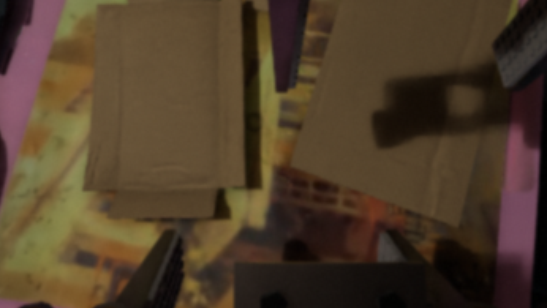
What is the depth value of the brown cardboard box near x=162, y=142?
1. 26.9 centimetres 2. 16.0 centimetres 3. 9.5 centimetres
1
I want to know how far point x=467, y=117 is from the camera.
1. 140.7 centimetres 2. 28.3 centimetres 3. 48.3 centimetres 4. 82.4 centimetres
2
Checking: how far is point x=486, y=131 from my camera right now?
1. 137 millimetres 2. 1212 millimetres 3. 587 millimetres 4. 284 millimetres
4
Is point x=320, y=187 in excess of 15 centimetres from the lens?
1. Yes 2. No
1
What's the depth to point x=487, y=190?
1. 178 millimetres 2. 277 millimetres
2
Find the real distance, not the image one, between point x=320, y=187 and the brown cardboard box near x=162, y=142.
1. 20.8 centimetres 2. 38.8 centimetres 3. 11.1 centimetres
3
